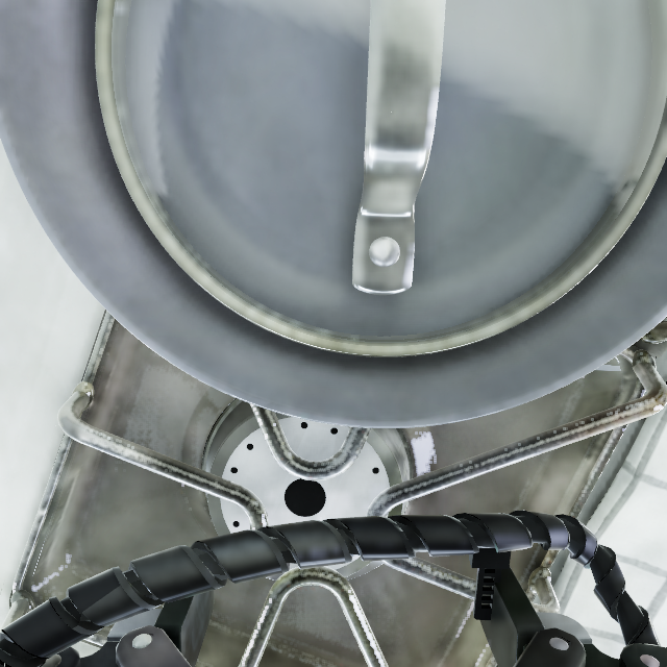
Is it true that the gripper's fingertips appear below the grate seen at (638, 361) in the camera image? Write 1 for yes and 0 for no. 1
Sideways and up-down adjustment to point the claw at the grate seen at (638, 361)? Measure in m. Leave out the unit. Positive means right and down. [0.119, -0.058]
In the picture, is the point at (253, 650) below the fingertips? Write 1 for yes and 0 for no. 1
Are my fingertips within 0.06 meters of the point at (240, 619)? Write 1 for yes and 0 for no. 0
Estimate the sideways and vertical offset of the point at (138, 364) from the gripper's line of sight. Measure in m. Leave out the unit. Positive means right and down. [-0.094, -0.050]
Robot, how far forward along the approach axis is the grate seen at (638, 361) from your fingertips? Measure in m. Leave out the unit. 0.045
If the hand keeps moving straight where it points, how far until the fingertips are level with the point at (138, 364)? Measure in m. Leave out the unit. 0.074
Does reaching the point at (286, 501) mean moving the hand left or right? left
